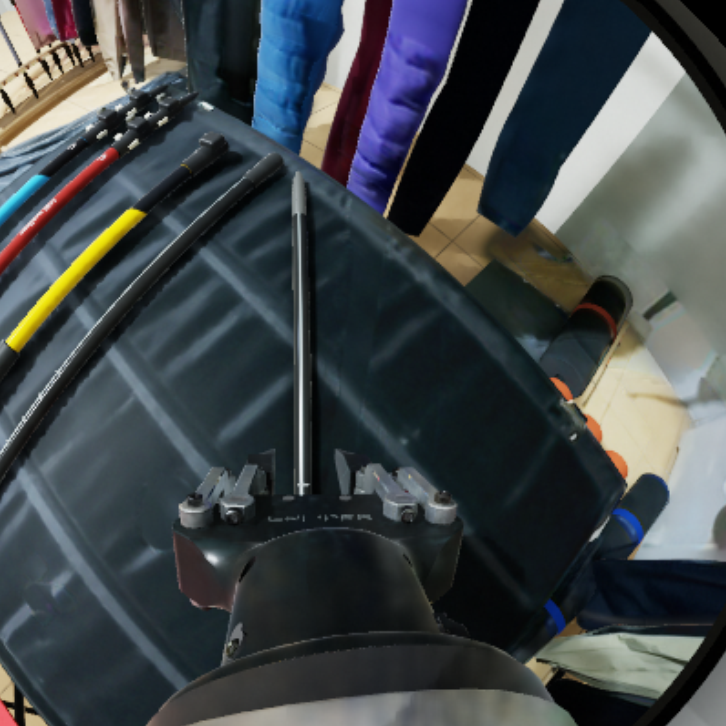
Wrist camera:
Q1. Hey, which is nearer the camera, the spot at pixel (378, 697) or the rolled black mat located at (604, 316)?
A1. The spot at pixel (378, 697), by the look of it.

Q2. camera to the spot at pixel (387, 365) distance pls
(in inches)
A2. Maybe 13.1 inches.

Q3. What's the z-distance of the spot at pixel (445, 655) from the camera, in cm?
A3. Looks like 3.8 centimetres.

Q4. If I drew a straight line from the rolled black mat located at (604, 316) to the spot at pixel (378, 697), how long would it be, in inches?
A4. Estimated: 42.9 inches.

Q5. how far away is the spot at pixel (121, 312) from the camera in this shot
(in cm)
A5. About 29.5 centimetres from the camera.

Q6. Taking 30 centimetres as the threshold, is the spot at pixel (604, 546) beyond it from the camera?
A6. yes

